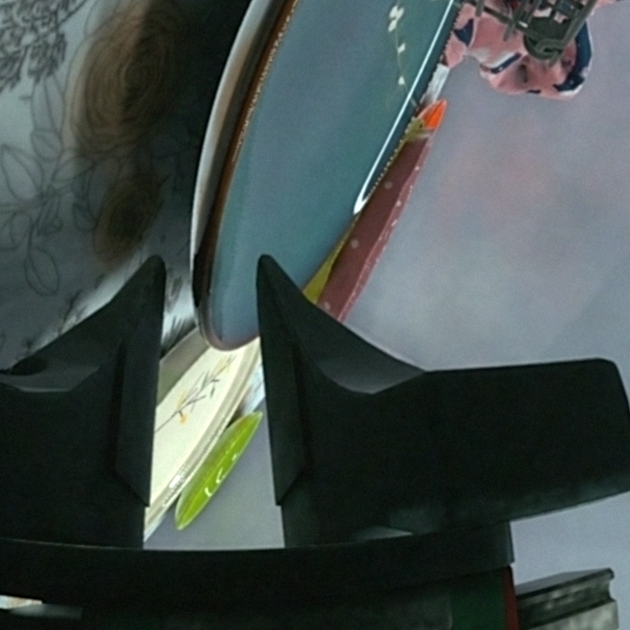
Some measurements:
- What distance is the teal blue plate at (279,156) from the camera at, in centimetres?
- Somewhere near 18 cm.
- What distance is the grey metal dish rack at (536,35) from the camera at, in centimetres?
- Somewhere near 28 cm.
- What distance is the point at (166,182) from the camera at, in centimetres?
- Somewhere near 14 cm.
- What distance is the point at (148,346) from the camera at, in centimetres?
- Somewhere near 11 cm.
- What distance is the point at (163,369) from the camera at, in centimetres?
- Somewhere near 21 cm.
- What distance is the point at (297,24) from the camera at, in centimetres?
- Somewhere near 13 cm.
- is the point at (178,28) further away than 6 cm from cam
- Yes
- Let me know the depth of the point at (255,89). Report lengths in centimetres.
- Looks like 8 cm.
